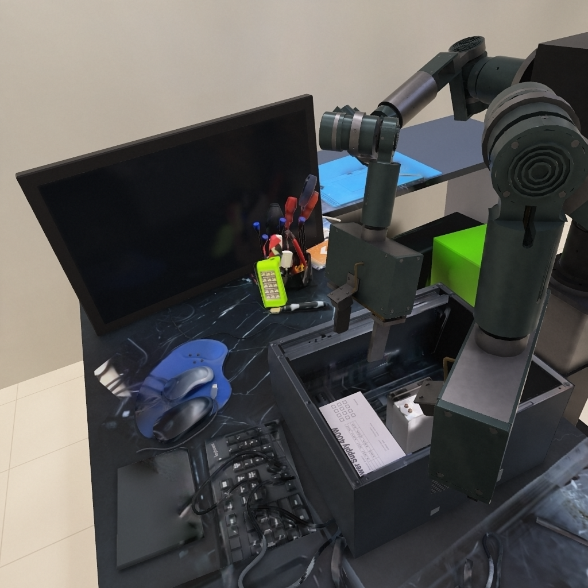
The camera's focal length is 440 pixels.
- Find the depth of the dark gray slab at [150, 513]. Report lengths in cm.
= 74
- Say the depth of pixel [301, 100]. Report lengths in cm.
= 113
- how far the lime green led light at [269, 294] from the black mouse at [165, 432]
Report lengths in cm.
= 44
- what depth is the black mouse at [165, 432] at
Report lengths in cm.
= 86
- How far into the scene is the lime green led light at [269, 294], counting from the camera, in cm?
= 115
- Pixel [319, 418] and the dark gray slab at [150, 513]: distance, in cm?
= 36
